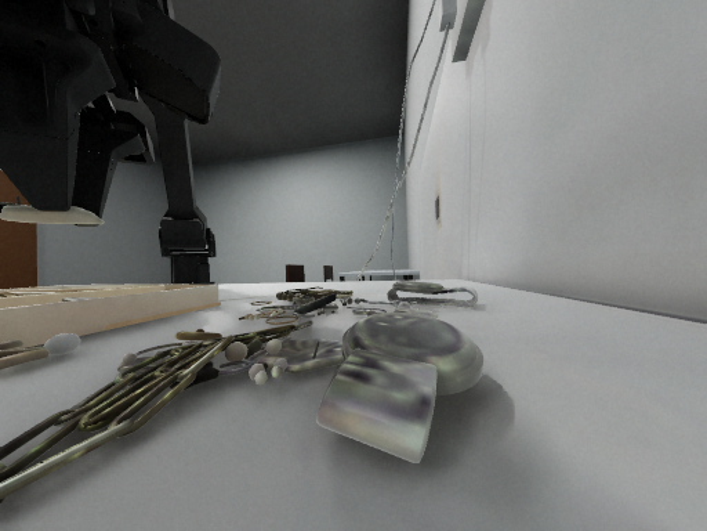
**Question:** Report the depth value at the earring at (36, 353). Round it.
**Answer:** 9 centimeters.

**Question:** Say the depth of the silver wristwatch at (441, 354). Round it.
**Answer:** 5 centimeters.

**Question:** What depth does the camera see the spot at (187, 163) at? Round it.
**Answer:** 40 centimeters.

